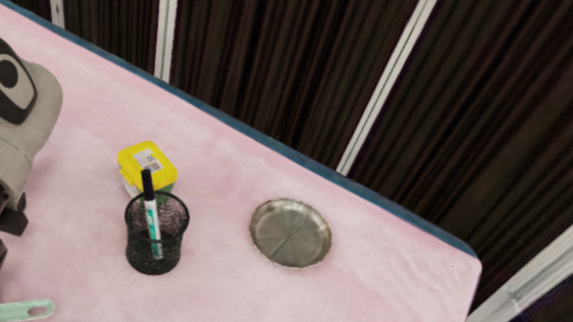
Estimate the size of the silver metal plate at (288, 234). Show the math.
True span ≈ 13.9 cm
Edge pixels: (249, 233), (332, 233)
Span in the image = 332 - 249 = 83 px
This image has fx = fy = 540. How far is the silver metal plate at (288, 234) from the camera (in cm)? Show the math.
Distance = focal length × true span / span in the image = 540 × 13.9 / 83 = 90.4 cm
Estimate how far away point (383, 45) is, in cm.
115.8
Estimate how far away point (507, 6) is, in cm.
88.8
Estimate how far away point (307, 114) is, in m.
1.365
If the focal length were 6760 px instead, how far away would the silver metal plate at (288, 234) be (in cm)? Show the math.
Distance = focal length × true span / span in the image = 6760 × 13.9 / 83 = 1132.1 cm
